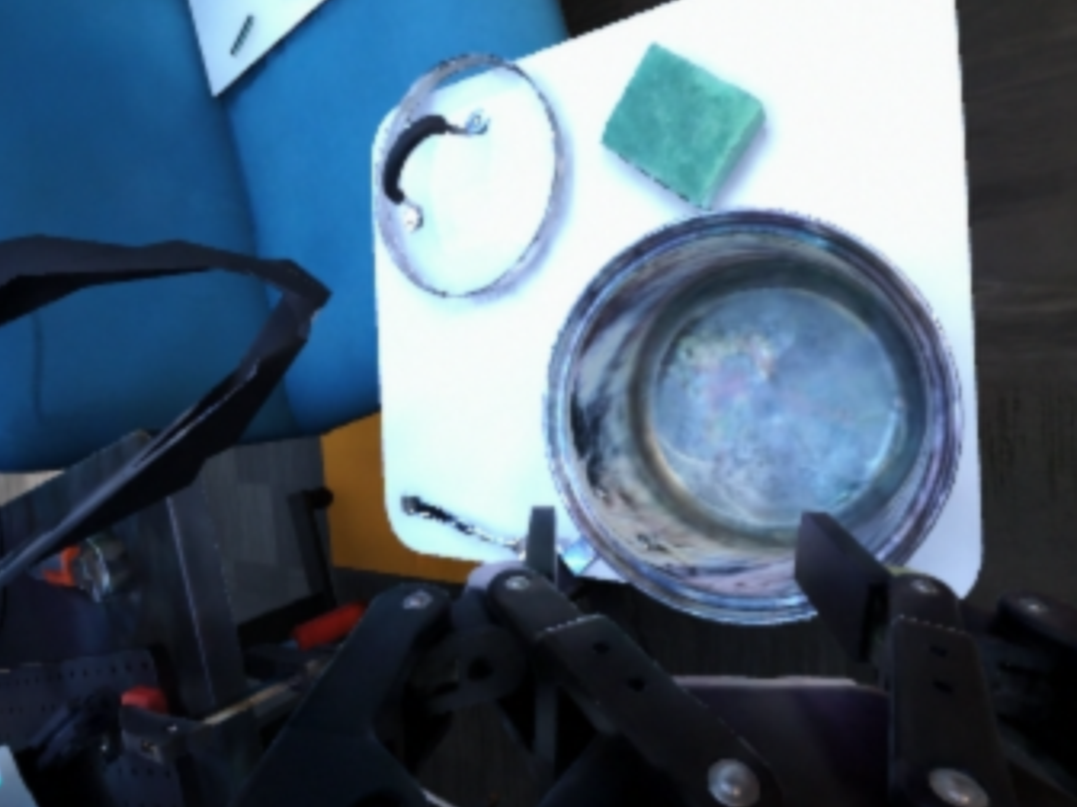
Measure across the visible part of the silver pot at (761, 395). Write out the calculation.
Physical span ≈ 17.8 cm
Edge pixels: (542, 416), (960, 416)
Span in pixels = 960 - 542 = 418 px
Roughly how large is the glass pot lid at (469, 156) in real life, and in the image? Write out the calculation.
Physical span ≈ 16.5 cm
Edge pixels: (469, 55), (469, 297)
Span in pixels = 297 - 55 = 242 px
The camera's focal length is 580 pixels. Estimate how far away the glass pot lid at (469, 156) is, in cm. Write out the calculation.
Depth = focal length * physical span / span in pixels = 580 * 16.5 / 242 = 39.5 cm
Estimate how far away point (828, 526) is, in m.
0.15
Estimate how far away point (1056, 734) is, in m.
0.11
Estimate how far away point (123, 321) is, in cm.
67.3
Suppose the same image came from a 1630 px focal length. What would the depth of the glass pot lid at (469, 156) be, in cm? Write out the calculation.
Depth = focal length * physical span / span in pixels = 1630 * 16.5 / 242 = 111.1 cm
